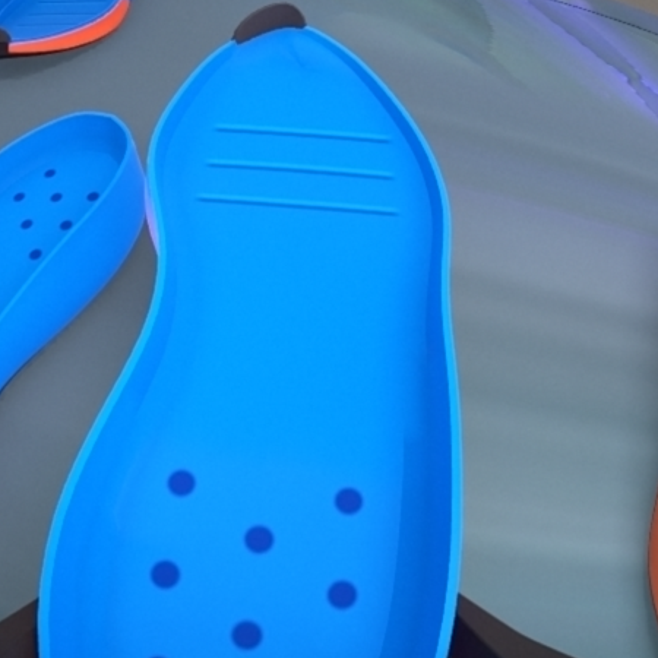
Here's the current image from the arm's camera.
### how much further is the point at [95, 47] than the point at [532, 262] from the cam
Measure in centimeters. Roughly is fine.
7 cm

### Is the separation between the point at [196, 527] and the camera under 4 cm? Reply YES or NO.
NO

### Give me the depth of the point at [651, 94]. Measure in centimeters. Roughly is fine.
36 cm

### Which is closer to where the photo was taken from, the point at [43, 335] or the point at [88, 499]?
The point at [88, 499]

